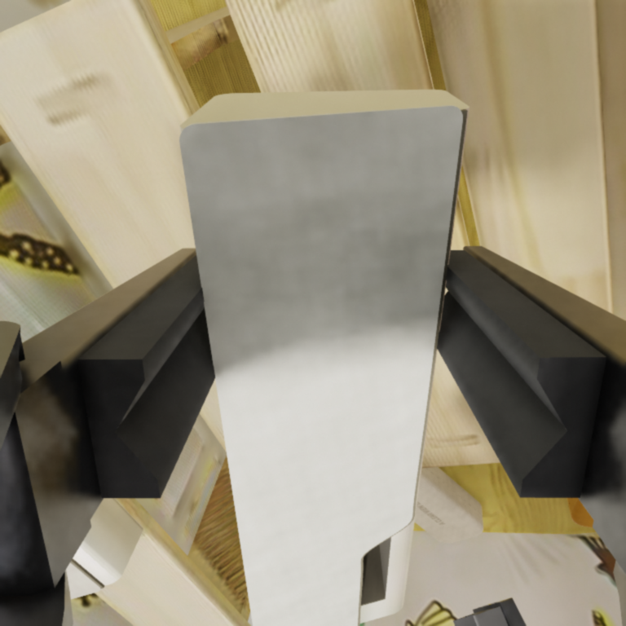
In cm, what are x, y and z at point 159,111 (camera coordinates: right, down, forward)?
(-4.8, -6.3, 15.8)

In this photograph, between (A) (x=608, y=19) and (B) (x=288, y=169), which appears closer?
(B) (x=288, y=169)

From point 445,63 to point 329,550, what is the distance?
0.220m

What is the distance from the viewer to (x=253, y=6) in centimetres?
18.9

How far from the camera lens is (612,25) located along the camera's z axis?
26.9 cm

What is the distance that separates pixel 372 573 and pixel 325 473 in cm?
6.7

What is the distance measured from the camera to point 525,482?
0.206 feet

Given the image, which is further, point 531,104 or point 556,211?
point 556,211

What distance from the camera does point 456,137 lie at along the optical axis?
8.6 cm

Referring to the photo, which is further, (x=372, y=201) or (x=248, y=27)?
(x=248, y=27)

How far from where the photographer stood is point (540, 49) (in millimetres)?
232

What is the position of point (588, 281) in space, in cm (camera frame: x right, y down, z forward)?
(16.2, -1.9, 29.8)

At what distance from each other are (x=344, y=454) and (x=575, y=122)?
218mm

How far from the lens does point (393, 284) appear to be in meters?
0.097

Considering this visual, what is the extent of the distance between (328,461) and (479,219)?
212mm

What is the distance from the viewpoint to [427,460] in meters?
0.332

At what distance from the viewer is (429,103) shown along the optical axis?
0.296ft
